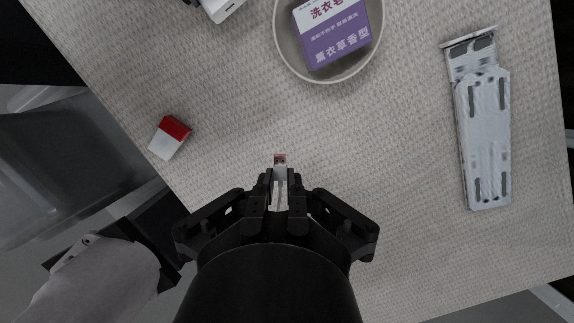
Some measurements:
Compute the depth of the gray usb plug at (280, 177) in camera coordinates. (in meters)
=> 0.204 m.
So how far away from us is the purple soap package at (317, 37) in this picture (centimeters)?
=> 21.0 cm.
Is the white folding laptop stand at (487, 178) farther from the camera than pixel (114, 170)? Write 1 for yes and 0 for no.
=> 0
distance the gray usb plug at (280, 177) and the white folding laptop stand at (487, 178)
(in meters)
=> 0.346 m.
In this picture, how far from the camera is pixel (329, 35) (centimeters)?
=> 20.9 cm.
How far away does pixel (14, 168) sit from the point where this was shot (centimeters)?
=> 32.4 cm.
